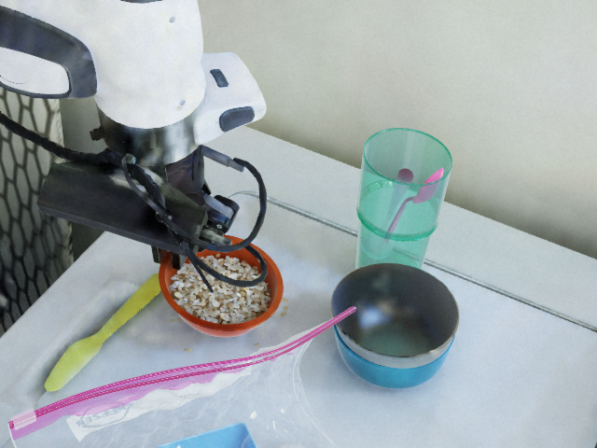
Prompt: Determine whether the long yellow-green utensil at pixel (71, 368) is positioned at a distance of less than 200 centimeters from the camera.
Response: Yep

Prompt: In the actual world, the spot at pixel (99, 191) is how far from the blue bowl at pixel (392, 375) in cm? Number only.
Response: 30

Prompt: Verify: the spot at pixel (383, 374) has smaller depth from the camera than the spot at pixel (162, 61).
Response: Nope

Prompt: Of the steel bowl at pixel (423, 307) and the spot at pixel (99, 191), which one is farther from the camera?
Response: steel bowl at pixel (423, 307)

